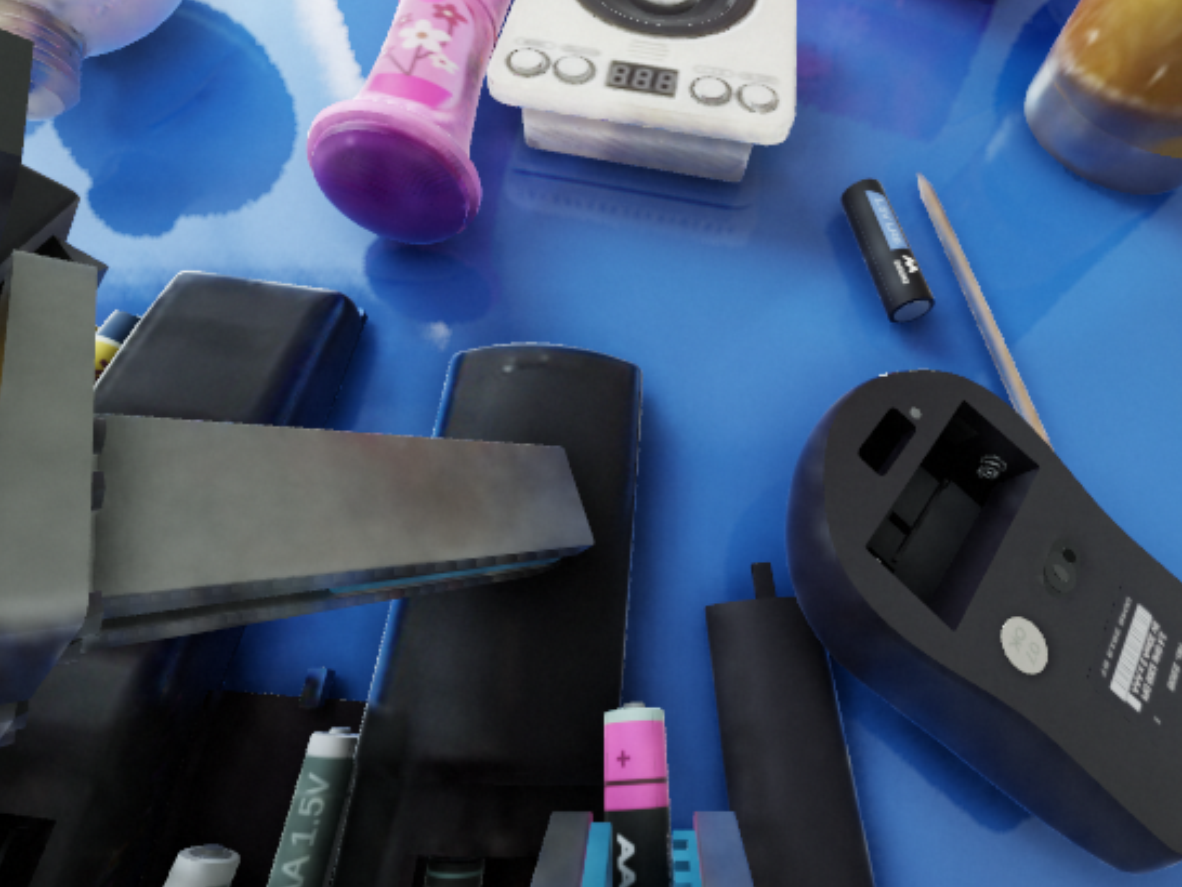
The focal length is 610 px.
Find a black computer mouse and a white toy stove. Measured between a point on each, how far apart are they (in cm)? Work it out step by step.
Black computer mouse: at (910, 470), depth: about 12.4 cm
White toy stove: at (657, 63), depth: about 19.7 cm
Offset across the image: about 13.3 cm
Depth offset = 19.7 - 12.4 = 7.3 cm
Distance = sqrt(offset across the image^2 + depth offset^2) = sqrt(13.3^2 + 7.3^2) = 15.2 cm
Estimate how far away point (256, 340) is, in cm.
14.9
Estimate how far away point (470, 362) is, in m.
0.157
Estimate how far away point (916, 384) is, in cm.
13.4
